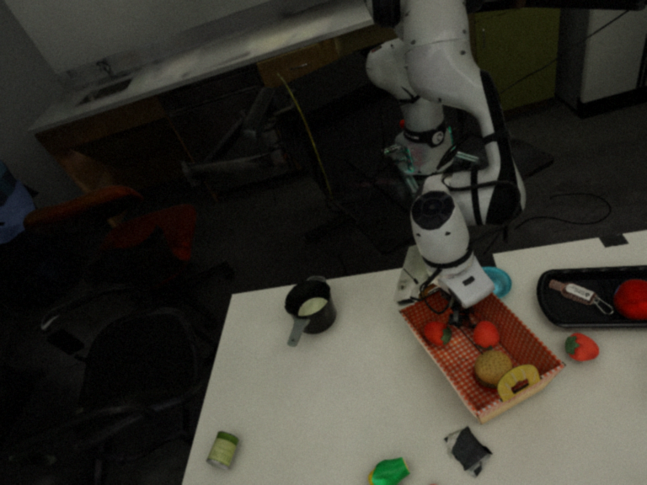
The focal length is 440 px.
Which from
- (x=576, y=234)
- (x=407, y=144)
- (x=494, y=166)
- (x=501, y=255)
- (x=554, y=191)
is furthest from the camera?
(x=554, y=191)

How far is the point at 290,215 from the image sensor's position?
2742 mm

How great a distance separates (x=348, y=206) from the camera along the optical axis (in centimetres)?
138.4

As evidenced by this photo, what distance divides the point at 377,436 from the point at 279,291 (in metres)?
0.49

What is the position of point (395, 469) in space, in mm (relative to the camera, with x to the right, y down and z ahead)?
(124, 392, 754)

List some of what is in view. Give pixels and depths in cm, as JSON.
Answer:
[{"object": "red toy fruit", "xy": [588, 349], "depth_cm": 80.6}, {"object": "black office chair", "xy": [166, 333], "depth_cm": 169.0}, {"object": "dark red chair", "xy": [165, 242], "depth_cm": 195.1}, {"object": "black pot", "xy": [305, 292], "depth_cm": 110.7}, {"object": "toy corn", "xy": [388, 471], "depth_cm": 75.2}]

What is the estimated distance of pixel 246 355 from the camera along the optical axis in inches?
42.32

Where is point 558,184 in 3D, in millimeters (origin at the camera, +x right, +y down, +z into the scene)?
(1221, -300, 2274)

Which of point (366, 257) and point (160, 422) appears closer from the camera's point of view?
point (160, 422)

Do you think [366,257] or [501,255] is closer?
[501,255]

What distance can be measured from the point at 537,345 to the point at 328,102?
50.05 inches

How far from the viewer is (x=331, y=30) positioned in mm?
2379

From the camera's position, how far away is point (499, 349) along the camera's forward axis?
0.90 metres

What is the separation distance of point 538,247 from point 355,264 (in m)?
1.27

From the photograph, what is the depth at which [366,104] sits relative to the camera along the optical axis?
1.83m

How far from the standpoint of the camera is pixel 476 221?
74.9cm

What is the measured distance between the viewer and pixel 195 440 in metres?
0.95

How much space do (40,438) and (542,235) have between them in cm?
209.0
